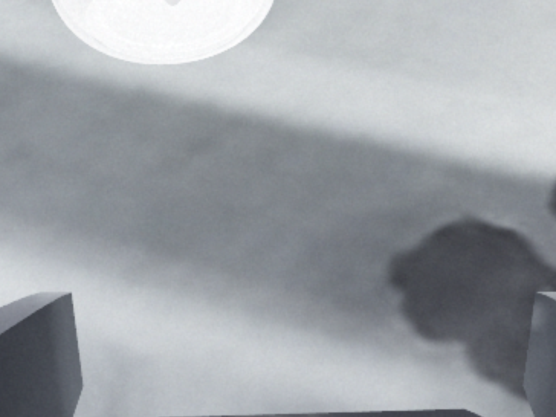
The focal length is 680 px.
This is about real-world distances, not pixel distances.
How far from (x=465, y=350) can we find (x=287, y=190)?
6.9 cm

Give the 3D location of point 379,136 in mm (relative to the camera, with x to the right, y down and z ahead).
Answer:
(32, -22, 214)

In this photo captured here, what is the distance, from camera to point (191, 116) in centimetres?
22.1

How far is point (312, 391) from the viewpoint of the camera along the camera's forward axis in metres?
0.155

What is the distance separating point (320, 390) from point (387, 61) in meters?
0.130

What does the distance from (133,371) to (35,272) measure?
0.137 ft

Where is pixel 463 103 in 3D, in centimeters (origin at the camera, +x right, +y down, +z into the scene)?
(6.1, -3.5, 22.5)

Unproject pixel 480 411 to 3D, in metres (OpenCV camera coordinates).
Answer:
(0.046, 0.046, 0.151)

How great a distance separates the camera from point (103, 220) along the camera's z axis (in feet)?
0.628

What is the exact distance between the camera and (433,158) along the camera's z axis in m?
0.207

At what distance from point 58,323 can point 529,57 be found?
0.192 m

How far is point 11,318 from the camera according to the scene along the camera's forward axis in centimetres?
10.6

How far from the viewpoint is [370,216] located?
19.2cm

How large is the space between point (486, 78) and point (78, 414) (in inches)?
6.65

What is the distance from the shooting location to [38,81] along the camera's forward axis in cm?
23.4

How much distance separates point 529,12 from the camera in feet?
0.855

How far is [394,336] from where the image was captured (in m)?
0.165
